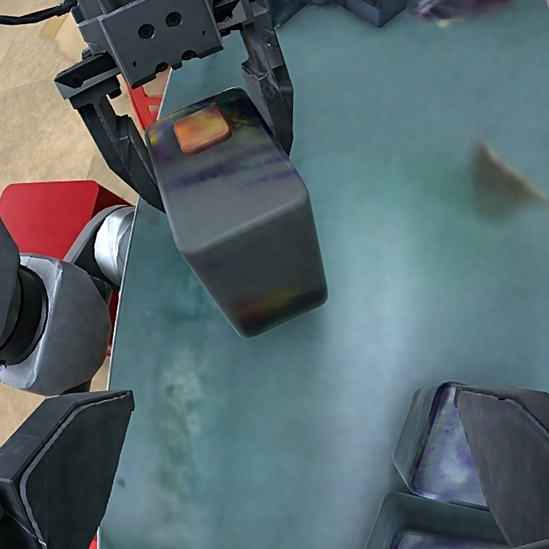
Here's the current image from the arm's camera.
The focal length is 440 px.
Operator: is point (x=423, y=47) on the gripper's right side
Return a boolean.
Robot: True
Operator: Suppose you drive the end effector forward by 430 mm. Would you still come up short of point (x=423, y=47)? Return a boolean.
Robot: False
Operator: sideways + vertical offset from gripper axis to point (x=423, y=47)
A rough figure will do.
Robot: Move the gripper 13 cm to the right and 18 cm up.
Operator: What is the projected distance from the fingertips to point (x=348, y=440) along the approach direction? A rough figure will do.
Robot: Estimated 14 cm.
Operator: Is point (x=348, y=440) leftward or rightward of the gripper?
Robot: Hmm, right.
